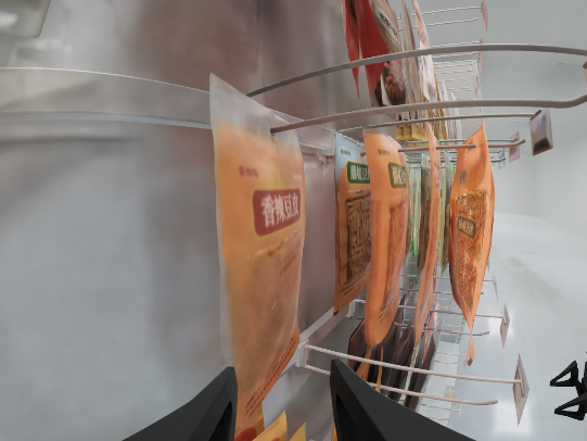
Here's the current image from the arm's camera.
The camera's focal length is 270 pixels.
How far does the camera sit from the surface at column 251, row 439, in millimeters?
223
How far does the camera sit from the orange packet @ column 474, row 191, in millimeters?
271
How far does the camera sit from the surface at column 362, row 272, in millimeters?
372
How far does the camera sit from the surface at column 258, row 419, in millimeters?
233
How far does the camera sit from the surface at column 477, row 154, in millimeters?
261
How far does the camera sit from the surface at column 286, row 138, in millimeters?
227
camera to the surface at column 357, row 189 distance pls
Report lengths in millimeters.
337
